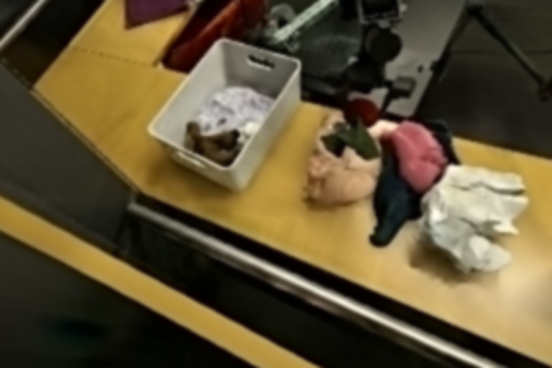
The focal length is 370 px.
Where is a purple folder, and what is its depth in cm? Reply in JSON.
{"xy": [136, 2], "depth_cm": 161.2}
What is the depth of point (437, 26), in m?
1.152
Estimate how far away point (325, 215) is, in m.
0.946
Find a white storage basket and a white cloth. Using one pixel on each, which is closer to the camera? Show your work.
White storage basket: pixel (165, 126), depth ≈ 107.9 cm
White cloth: pixel (460, 241), depth ≈ 76.4 cm
Depths: 76.4 < 107.9
Closer to the camera: white cloth
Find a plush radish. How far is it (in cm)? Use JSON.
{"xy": [360, 113], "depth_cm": 81.6}
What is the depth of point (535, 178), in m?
0.872
